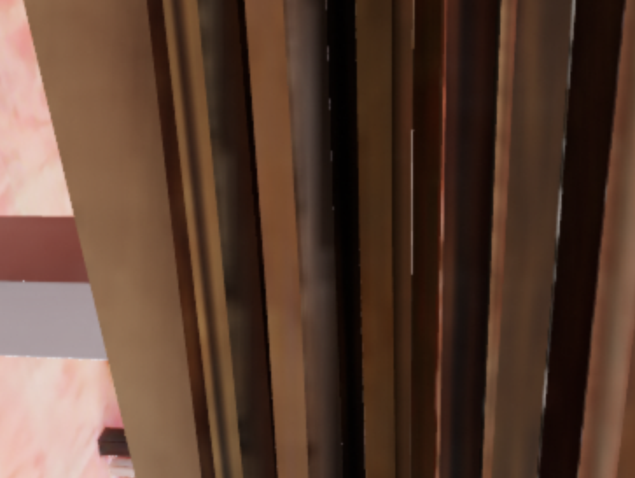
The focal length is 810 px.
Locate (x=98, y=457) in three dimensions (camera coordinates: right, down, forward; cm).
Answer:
(-49.9, 49.9, 181.3)

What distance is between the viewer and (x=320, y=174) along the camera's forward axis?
72 mm

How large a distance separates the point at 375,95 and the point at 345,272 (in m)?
0.021

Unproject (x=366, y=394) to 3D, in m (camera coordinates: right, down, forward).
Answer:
(0.005, 0.014, 0.074)

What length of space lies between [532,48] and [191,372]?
48 mm

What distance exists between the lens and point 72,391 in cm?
168.6

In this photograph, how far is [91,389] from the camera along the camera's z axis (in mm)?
1779

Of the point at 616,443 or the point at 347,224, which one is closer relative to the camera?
the point at 616,443

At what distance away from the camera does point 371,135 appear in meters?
0.066

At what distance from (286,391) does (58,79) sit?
56 millimetres

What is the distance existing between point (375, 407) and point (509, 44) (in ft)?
0.131

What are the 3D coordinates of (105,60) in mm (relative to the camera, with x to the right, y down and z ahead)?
(-26, -22, 100)

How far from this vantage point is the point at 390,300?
0.233 ft

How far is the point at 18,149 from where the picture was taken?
4.850ft

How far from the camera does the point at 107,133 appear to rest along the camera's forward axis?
0.104 meters

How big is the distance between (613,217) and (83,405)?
1.802m

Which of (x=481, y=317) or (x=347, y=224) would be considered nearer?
(x=481, y=317)

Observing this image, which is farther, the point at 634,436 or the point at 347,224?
the point at 347,224

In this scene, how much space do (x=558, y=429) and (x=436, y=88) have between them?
3.6cm

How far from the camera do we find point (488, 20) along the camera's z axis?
0.154 feet

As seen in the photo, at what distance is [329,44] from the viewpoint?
0.238ft
